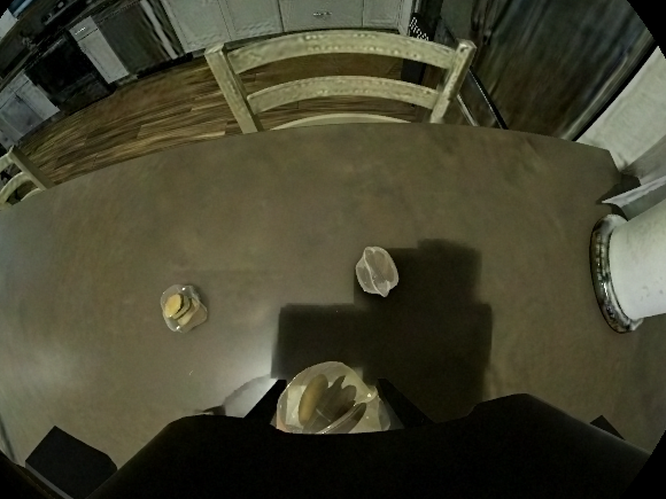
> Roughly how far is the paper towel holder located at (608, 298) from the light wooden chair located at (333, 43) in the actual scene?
Going straight from the paper towel holder located at (608, 298) to the light wooden chair located at (333, 43) covers 57.4 cm.
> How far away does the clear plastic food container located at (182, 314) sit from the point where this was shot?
The distance from the camera to the clear plastic food container located at (182, 314) is 21.8 cm.
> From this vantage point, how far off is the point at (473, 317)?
The point at (473, 317) sits 24.0 cm from the camera.
